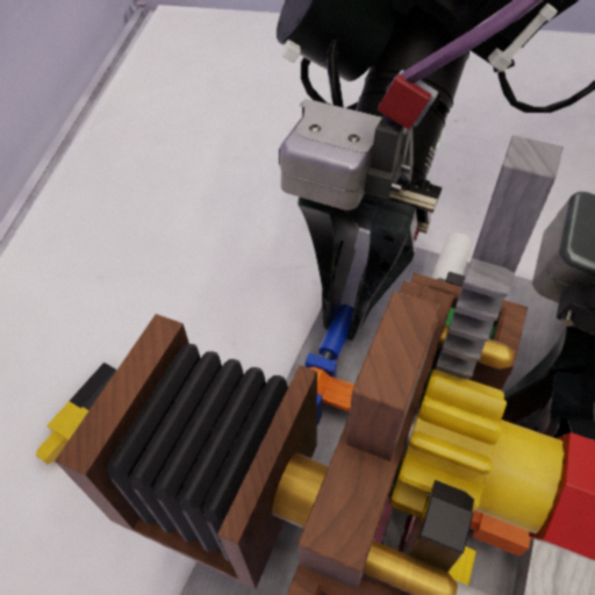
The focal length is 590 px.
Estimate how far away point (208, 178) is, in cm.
56.0
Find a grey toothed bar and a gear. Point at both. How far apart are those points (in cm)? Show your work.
Grey toothed bar: at (465, 346), depth ≈ 15.6 cm
Gear: at (465, 416), depth ≈ 14.8 cm
Gap across the image ≈ 1.7 cm
Depth gap = 15.6 - 14.8 = 0.8 cm
Straight-line distance = √(gap across the image² + depth gap²) = √(1.7² + 0.8²) = 1.9 cm
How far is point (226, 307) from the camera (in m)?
0.469
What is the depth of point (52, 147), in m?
0.612
